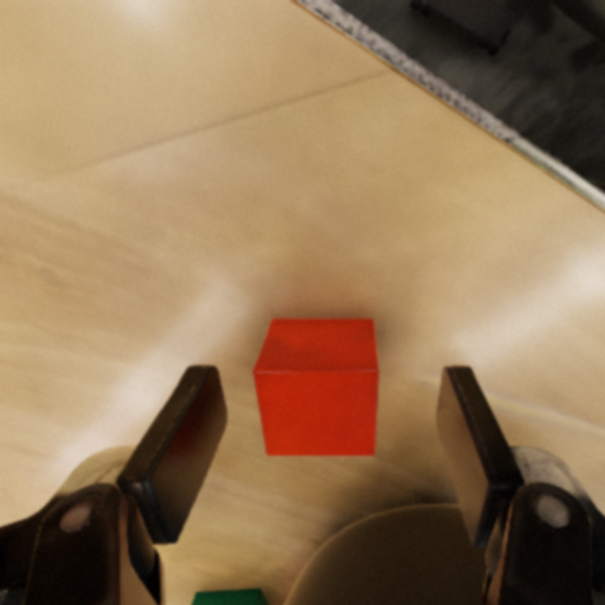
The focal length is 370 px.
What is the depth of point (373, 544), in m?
0.144
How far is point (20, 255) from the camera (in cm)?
10.8
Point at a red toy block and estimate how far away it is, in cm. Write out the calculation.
Location: (300, 409)
Opposite edges: (316, 317), (316, 455)
Size in the image = 455 - 317 = 138 px
Actual size ≈ 4.1 cm
Depth = focal length * actual size / size in the image = 370 * 4.1 / 138 = 11.0 cm
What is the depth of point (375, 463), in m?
0.152
